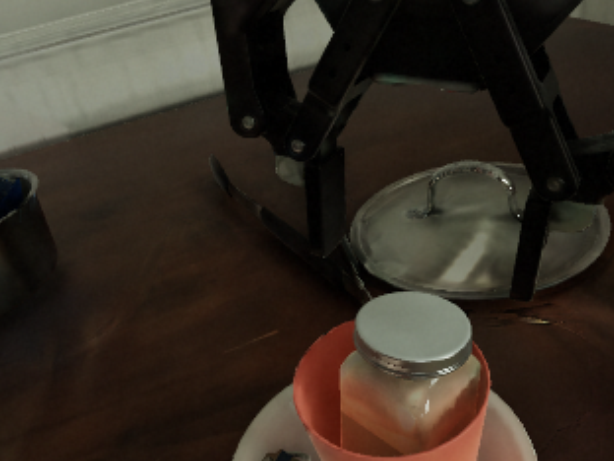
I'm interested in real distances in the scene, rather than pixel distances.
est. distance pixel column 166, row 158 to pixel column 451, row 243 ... 405 millimeters
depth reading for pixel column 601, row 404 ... 317 millimeters
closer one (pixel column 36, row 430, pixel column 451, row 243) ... Pixel column 36, row 430
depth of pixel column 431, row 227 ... 466 millimeters
